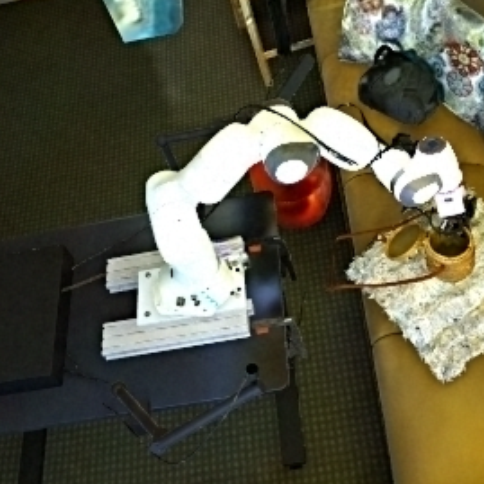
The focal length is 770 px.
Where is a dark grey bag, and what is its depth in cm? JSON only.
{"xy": [393, 83], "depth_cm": 259.3}
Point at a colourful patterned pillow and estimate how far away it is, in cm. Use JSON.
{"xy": [470, 81], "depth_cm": 252.7}
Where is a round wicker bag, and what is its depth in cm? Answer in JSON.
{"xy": [407, 238], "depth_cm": 214.5}
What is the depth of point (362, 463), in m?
2.443
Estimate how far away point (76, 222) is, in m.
3.322
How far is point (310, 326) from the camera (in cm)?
277.6
